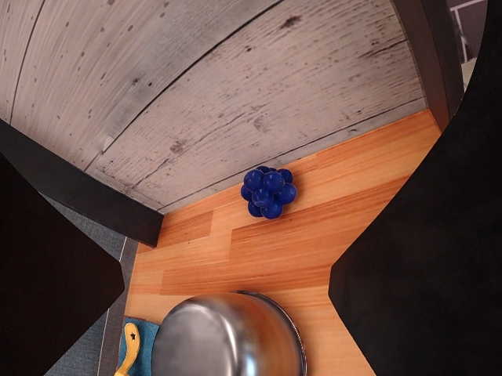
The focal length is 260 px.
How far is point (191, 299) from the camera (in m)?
0.158
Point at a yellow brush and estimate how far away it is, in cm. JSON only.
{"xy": [135, 348], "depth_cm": 22.7}
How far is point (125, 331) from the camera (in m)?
0.241
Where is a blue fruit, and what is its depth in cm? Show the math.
Location: (272, 184)
Opposite edges: (240, 188), (296, 196)
Size in pixels = √((296 - 240)² + (196 - 188)²) = 57 px
Real size ≈ 4.5 cm
Distance = focal length · real size / size in pixels = 260 · 4.5 / 57 = 20.5 cm
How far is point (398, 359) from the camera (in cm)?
3.8
